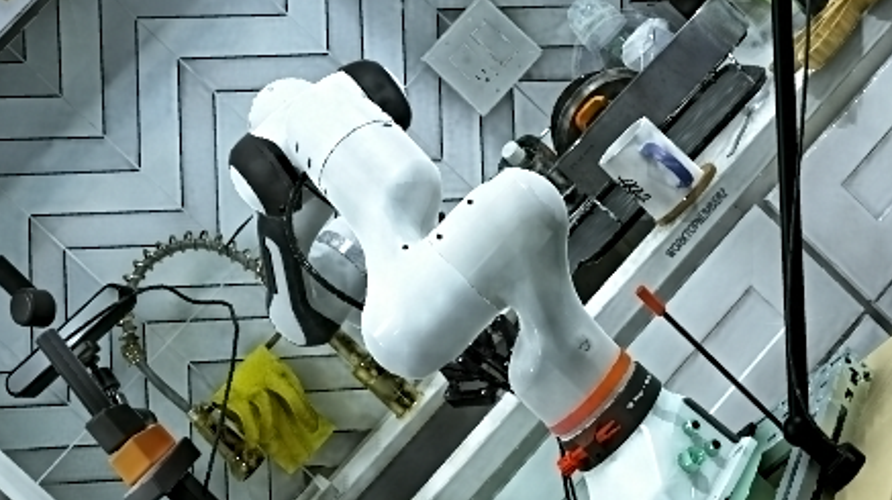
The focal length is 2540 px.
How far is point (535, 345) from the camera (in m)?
2.59
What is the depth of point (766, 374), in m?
3.00
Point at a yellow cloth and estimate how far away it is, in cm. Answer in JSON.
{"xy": [264, 380], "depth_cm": 340.8}
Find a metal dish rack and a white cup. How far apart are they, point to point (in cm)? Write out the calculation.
Metal dish rack: at (715, 25), depth ≈ 316.5 cm
White cup: at (652, 166), depth ≈ 298.4 cm
Difference in the image plane ≈ 19.3 cm
Depth difference = 316.5 - 298.4 = 18.1 cm
Straight-line distance = √(difference in the image plane² + depth difference²) = √(19.3² + 18.1²) = 26.5 cm
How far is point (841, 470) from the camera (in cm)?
241.6
